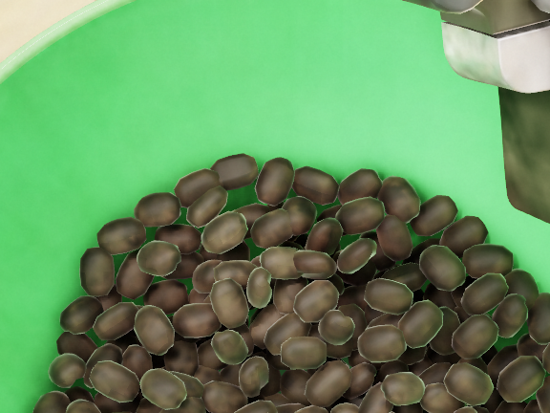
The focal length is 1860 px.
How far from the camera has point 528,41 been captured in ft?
0.97

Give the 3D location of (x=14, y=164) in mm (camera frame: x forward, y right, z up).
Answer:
(363, -51, 8)

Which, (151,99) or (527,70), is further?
(151,99)

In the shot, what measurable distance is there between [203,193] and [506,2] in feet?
0.36

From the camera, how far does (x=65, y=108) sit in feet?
1.19

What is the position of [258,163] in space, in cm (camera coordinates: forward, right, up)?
(39.0, -0.4, 0.9)

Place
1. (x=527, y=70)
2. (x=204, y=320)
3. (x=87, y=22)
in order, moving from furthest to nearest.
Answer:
(x=204, y=320), (x=87, y=22), (x=527, y=70)

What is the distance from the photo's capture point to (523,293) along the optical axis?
37.3cm

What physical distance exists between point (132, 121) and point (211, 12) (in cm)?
3.0

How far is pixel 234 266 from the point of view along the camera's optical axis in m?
0.38

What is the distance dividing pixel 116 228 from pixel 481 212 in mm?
75

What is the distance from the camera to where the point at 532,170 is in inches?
12.40

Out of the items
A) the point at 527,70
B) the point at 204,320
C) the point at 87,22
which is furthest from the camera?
the point at 204,320

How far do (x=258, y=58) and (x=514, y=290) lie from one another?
6.9cm

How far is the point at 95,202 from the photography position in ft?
1.25

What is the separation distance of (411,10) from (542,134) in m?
0.06

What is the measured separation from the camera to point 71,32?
13.87 inches

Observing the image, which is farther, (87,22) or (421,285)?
(421,285)

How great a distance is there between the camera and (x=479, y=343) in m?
0.37

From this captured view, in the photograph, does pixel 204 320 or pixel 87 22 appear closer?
pixel 87 22

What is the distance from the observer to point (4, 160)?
36.0cm

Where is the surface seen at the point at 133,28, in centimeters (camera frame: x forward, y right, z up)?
(35.8, -2.7, 3.4)

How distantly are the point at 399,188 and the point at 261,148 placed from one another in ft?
0.10
